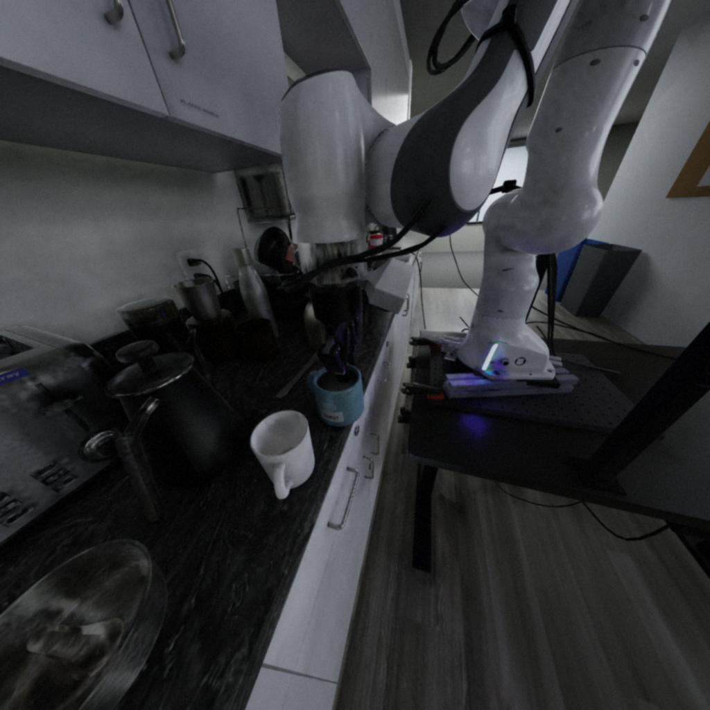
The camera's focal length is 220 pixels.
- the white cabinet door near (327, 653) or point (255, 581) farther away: the white cabinet door near (327, 653)
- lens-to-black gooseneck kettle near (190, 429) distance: 0.293 meters
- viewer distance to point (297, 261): 0.330 meters
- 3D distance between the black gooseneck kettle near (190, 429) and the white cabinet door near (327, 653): 0.590 meters
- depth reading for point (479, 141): 0.170 meters
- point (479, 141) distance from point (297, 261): 0.244 meters
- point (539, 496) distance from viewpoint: 1.055 meters
